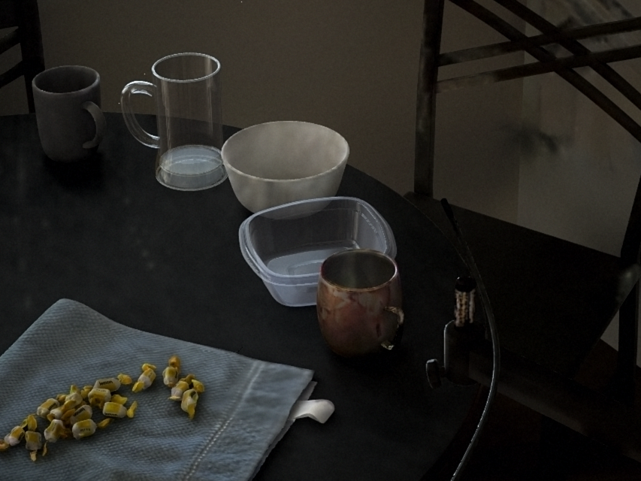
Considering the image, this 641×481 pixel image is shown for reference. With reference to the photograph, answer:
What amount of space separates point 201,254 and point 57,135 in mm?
303

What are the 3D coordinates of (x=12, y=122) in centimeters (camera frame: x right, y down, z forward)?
(-42.8, -16.4, 232.2)

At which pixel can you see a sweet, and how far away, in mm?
(31, 438), 1679 mm

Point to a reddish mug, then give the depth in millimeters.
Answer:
[357,329], 1785 millimeters

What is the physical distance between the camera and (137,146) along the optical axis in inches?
88.79

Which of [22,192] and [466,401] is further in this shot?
[22,192]

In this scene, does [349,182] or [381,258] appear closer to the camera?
[381,258]

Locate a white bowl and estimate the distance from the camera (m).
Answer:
(283, 162), 2.158 m

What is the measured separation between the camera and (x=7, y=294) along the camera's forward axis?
194.5 cm

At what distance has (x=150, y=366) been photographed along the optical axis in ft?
5.88

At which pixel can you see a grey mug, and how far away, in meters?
[68,115], 2.169 meters

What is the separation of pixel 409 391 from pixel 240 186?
1.327 ft

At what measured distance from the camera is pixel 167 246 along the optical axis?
203.3 cm

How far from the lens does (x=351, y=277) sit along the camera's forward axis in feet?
6.10

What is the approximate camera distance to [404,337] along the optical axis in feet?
6.11

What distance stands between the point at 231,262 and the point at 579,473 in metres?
1.05

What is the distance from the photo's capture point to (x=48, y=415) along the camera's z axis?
1704mm

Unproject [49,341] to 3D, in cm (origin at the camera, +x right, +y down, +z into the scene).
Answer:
(-29.8, 11.1, 184.2)

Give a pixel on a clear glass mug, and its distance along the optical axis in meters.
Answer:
[183,158], 2.129 meters

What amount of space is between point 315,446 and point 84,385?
26.7cm

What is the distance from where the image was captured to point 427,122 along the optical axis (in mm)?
2745

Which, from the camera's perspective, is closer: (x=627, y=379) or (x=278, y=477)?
(x=278, y=477)
